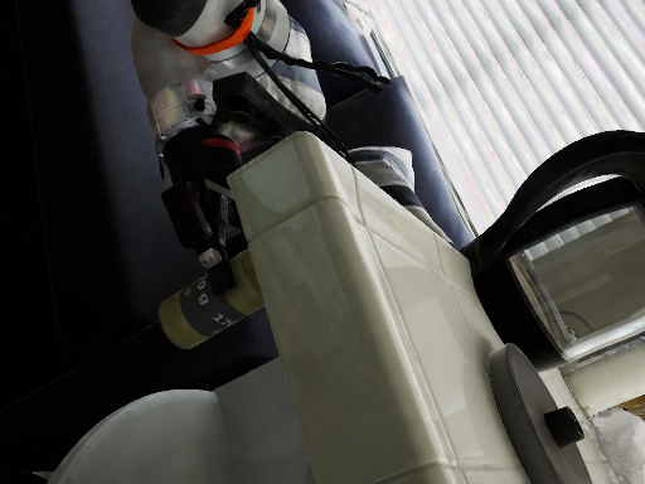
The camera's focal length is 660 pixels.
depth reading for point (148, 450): 61.6 centimetres
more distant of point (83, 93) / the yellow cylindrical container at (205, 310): Point (83, 93)
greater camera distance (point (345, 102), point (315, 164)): Point (345, 102)
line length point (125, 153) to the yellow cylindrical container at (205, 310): 65.3 centimetres
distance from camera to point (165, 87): 66.7 centimetres
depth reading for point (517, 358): 53.2 centimetres
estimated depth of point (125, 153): 117.3 centimetres
